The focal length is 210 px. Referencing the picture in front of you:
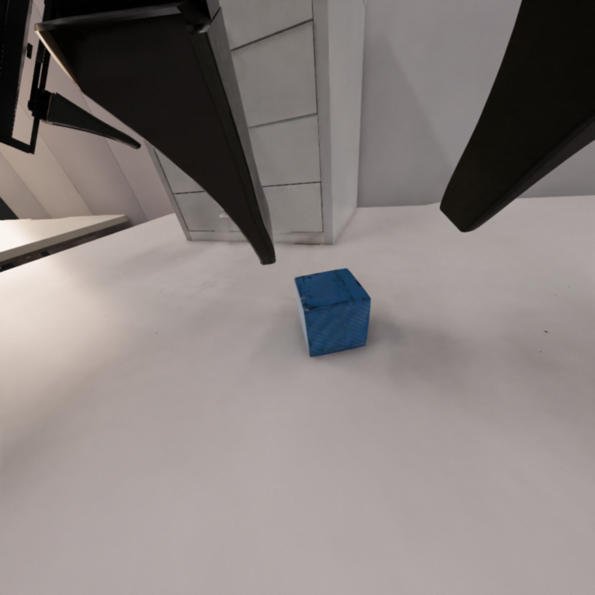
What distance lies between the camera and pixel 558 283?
20.9 centimetres

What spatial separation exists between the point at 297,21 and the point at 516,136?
0.987ft

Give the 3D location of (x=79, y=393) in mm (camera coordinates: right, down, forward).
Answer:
(-181, 80, 171)

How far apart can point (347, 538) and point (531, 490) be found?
0.088m

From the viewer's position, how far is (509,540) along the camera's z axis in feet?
0.281

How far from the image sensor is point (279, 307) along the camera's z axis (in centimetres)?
23.4

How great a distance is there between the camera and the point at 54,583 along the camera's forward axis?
9.1 centimetres

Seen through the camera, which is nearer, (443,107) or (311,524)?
(311,524)

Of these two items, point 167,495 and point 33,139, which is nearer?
point 167,495

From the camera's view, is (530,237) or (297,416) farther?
(530,237)

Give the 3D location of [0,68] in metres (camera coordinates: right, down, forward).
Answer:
(-0.242, -0.187, 0.169)

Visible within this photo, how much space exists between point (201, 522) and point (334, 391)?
0.315 feet

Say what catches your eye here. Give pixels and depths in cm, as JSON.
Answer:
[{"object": "blue block", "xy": [334, 329], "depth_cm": 15.7}]

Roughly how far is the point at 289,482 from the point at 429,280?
9.28 inches

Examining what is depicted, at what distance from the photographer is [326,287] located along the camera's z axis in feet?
0.537

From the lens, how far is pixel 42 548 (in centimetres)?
10.0

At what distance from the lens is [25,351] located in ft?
0.736

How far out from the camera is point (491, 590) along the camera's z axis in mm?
77
